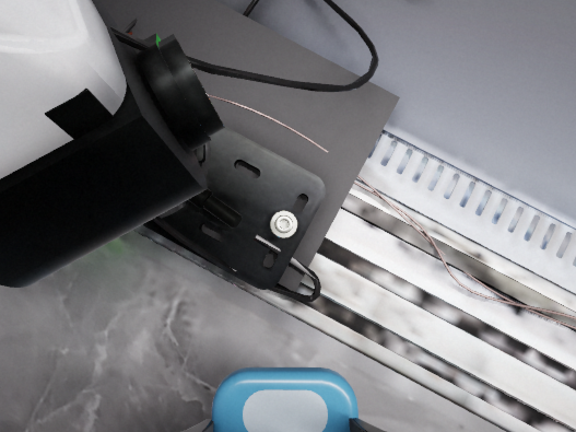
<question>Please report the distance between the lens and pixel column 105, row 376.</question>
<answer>I'd say 10.5 inches.</answer>
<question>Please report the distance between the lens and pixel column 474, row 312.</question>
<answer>I'd say 10.6 inches.</answer>
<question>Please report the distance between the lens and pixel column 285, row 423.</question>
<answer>I'd say 7.2 inches.</answer>
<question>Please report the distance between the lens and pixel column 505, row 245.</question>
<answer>I'd say 10.9 inches.</answer>
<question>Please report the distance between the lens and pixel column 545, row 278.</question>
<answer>I'd say 10.8 inches.</answer>
